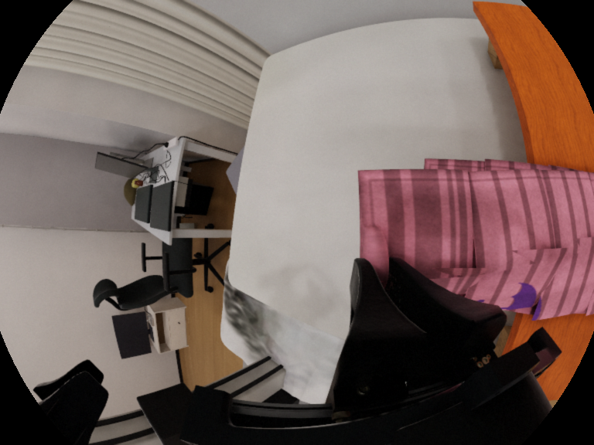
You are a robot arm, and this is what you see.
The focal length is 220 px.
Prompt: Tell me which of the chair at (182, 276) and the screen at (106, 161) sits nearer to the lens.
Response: The screen, I think.

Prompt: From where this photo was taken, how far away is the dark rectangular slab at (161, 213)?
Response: 108.4 cm, roughly.

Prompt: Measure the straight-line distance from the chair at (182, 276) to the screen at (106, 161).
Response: About 89.5 cm apart.

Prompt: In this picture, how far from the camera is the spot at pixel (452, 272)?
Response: Around 11.3 cm.

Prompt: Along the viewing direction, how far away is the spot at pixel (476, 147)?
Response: I'd say 21.9 cm.

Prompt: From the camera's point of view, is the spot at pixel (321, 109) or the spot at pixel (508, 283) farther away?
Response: Farther: the spot at pixel (321, 109)

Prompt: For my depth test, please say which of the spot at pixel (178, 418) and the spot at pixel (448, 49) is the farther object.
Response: The spot at pixel (178, 418) is farther.

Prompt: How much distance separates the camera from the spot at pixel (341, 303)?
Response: Roughly 33.4 cm.

